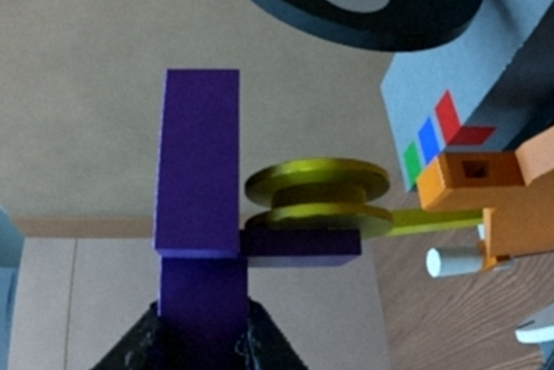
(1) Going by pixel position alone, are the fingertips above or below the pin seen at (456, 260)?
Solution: below
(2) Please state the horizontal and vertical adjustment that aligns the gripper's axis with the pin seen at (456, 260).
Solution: 138 mm right / 74 mm down
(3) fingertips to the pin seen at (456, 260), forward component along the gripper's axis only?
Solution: 113 mm
